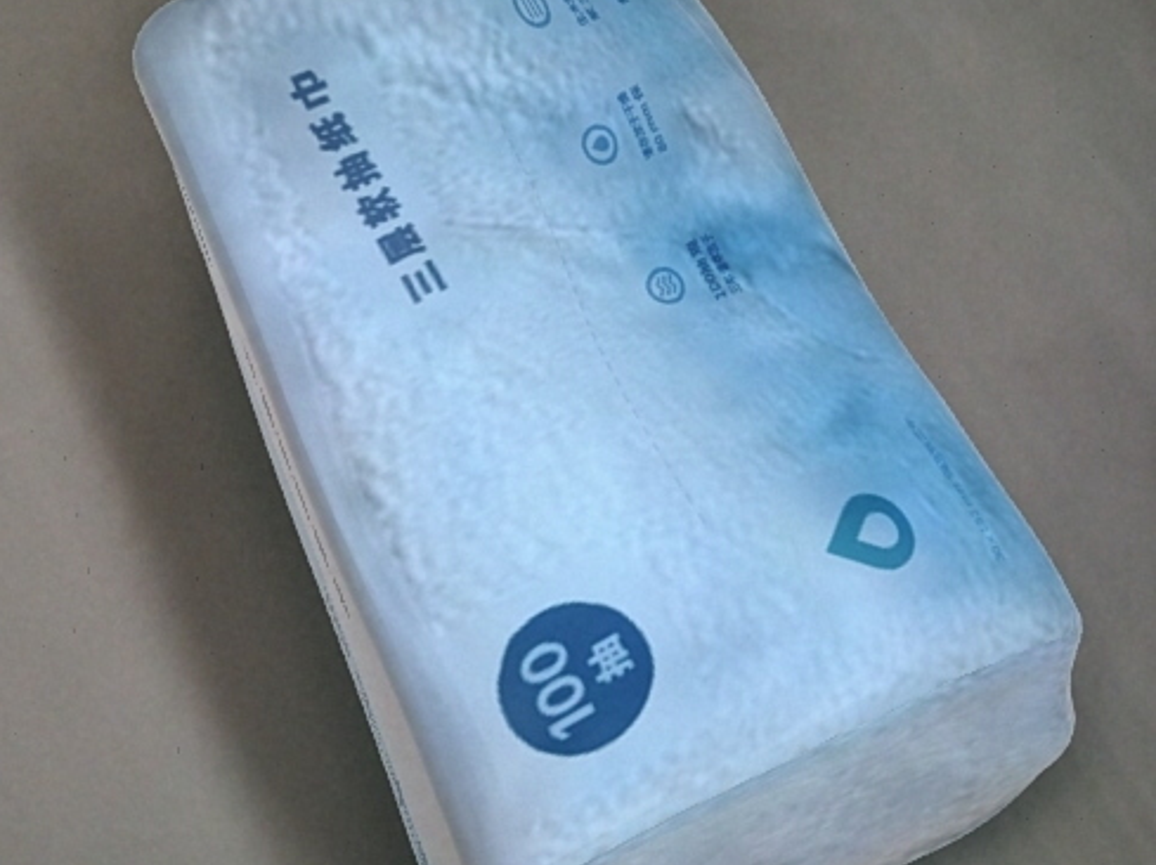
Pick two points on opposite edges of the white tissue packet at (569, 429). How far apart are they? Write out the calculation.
True span ≈ 9.0 cm
Edges: (295, 528), (883, 316)
Span in the image = √((883 − 295)² + (528 − 316)²) = 625 px
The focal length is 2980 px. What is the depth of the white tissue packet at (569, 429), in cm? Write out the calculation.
Depth = focal length × true span / span in the image = 2980 × 9.0 / 625 = 42.9 cm
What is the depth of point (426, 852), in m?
0.44
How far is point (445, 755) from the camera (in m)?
0.41
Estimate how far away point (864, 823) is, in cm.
43.7
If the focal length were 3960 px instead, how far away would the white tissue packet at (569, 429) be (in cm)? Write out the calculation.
Depth = focal length × true span / span in the image = 3960 × 9.0 / 625 = 57.0 cm
